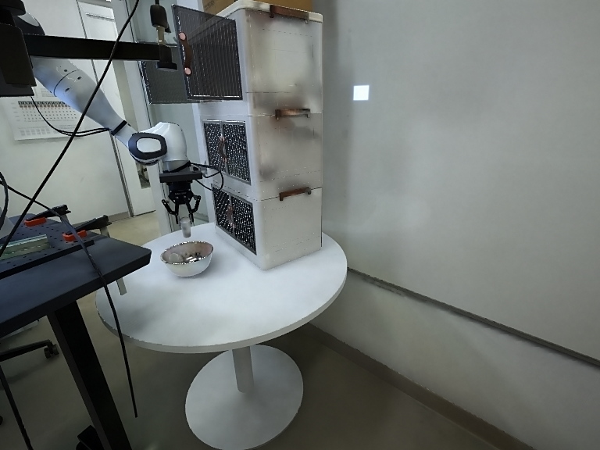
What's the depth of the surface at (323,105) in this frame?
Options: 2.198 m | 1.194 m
1.194 m
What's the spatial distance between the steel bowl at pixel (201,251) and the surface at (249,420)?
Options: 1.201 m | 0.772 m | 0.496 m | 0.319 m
0.772 m
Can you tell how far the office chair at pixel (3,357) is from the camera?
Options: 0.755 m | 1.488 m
1.488 m
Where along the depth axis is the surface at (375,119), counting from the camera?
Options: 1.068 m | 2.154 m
1.068 m
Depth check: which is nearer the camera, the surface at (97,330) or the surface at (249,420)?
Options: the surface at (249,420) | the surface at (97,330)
the surface at (249,420)
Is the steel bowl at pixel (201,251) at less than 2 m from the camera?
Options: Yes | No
Yes
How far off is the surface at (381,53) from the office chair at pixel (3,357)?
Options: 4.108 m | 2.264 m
2.264 m
